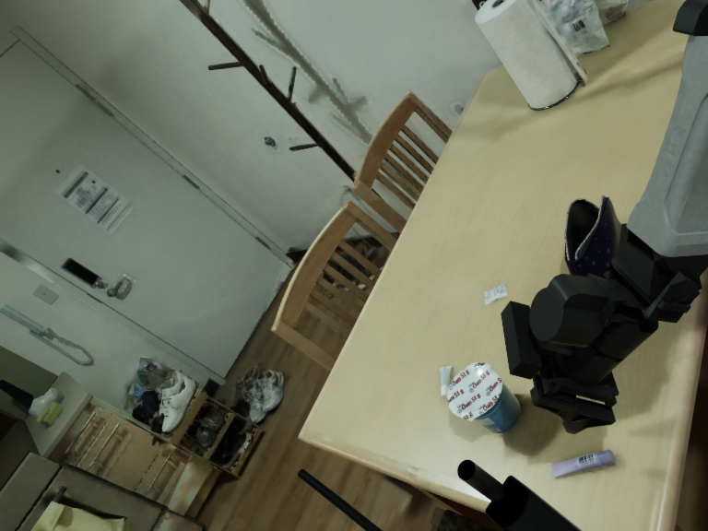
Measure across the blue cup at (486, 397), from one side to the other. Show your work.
Actual size: about 8.8 cm
Edges: (461, 417), (505, 384)
Size in pixels = sqrt((505 - 461)^2 + (417 - 384)^2) = 55 px
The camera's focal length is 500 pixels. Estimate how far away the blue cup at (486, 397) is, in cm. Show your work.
Depth = focal length * actual size / size in pixels = 500 * 8.8 / 55 = 80.0 cm
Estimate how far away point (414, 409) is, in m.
0.957
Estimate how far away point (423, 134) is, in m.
2.043
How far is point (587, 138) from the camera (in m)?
1.108
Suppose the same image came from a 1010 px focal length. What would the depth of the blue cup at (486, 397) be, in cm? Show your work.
Depth = focal length * actual size / size in pixels = 1010 * 8.8 / 55 = 161.6 cm
